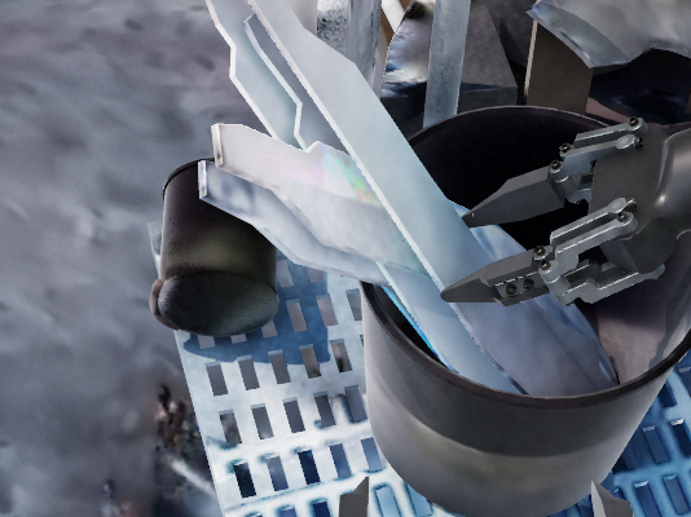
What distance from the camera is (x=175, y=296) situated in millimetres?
903

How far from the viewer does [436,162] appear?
844 millimetres

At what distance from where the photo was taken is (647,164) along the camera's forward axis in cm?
70.5

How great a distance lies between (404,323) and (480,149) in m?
0.150

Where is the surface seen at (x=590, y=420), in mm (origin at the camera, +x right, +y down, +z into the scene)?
(129, 86, 752)

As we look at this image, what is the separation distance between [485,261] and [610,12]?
0.239m

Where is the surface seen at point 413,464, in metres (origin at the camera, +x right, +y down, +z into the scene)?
(0.040, 0.122, 0.853)

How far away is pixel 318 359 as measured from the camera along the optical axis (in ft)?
3.080

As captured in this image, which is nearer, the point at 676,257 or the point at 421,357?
the point at 421,357

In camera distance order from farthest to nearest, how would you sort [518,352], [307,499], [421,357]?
1. [307,499]
2. [518,352]
3. [421,357]

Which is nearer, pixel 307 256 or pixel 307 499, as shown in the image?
pixel 307 256

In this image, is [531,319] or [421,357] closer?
[421,357]

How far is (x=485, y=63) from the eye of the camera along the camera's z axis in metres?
0.993

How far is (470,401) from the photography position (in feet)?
2.433

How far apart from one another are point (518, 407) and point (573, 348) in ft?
0.461

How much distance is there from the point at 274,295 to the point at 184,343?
0.077m

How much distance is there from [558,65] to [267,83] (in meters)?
0.308

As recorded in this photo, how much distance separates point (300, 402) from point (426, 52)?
26.3cm

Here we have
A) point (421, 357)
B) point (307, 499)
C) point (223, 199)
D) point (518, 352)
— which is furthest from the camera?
point (307, 499)

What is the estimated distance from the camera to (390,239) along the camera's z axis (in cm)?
75.3

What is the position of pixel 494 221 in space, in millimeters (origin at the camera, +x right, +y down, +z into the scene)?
(82, -20, 780)

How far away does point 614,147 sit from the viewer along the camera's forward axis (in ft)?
2.375

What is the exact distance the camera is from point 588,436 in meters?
0.772
